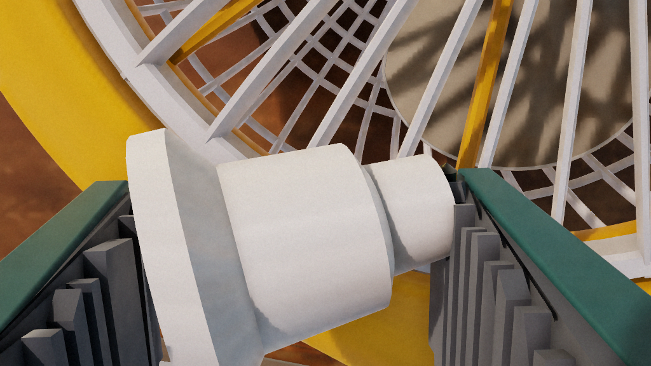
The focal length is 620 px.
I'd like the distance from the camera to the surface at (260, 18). Around 21.0 cm.
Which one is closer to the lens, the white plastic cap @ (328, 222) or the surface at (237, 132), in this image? The white plastic cap @ (328, 222).
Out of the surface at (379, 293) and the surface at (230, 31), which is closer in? The surface at (379, 293).
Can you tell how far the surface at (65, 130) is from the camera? Around 11.3 cm.
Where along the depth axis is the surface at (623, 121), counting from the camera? Around 14.5 cm.
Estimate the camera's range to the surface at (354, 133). Around 23.1 cm.
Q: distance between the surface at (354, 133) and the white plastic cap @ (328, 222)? Around 17.4 cm.
